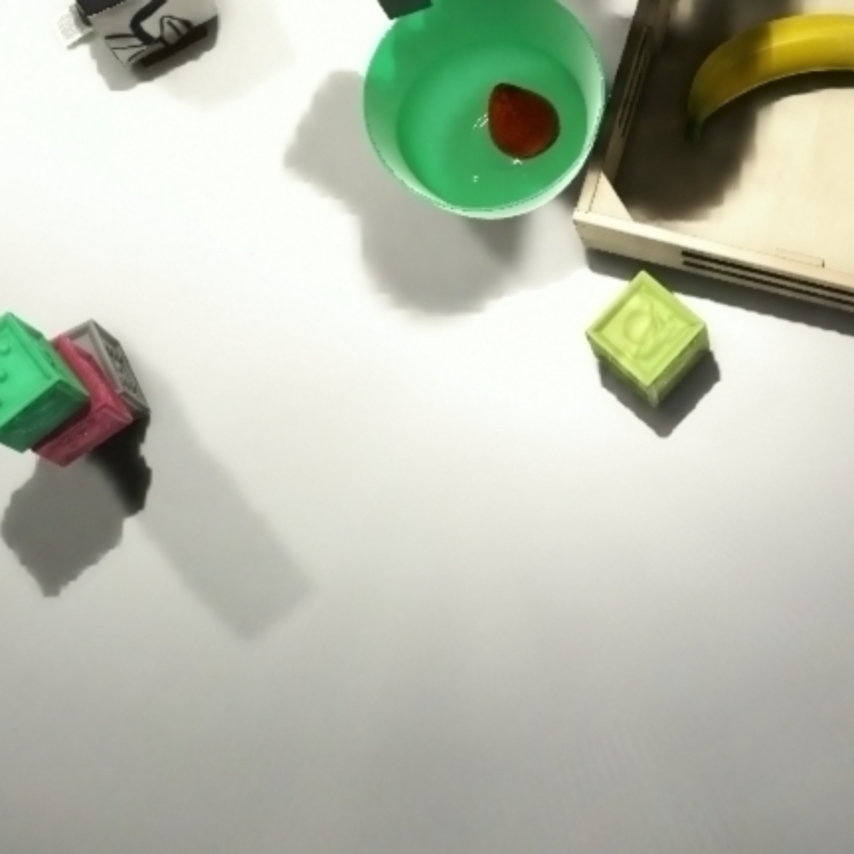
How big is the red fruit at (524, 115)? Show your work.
True size ≈ 4.5 cm
Edges: (524, 89), (524, 160)
Apparent size = 160 − 89 = 71 px
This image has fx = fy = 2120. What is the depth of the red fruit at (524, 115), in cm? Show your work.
Depth = focal length × true size ÷ apparent size = 2120 × 4.5 ÷ 71 = 134.4 cm
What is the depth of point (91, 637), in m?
1.350
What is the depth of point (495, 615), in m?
1.328
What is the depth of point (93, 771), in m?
1.330
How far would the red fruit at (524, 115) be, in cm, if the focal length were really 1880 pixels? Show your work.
Depth = focal length × true size ÷ apparent size = 1880 × 4.5 ÷ 71 = 119.2 cm
